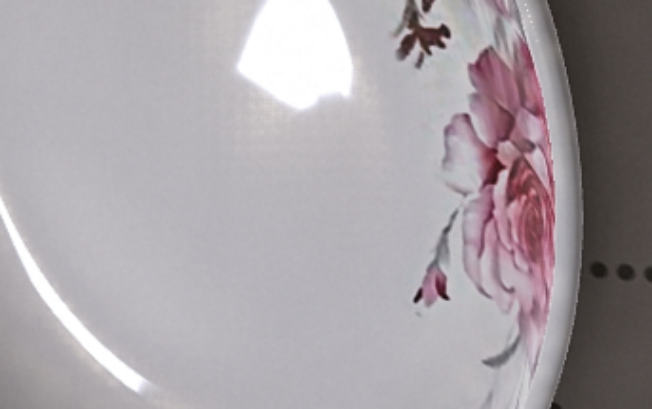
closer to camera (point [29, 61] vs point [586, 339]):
point [586, 339]
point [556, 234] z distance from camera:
6.2 in
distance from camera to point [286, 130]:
8.3 in
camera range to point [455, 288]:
7.8 in
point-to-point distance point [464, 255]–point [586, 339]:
1.1 in
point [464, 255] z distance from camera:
7.7 in
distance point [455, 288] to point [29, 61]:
4.8 in
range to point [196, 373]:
9.8 in
